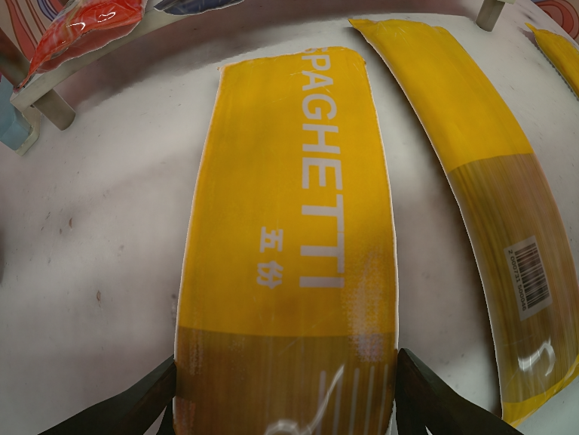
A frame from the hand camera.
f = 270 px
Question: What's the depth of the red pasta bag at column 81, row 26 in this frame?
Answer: 0.084 metres

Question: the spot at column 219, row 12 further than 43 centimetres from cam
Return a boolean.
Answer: False

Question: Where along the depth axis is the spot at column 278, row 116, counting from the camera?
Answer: 0.105 metres

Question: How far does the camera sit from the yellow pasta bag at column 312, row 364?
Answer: 0.074 metres

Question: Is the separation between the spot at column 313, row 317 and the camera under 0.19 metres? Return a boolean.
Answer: True

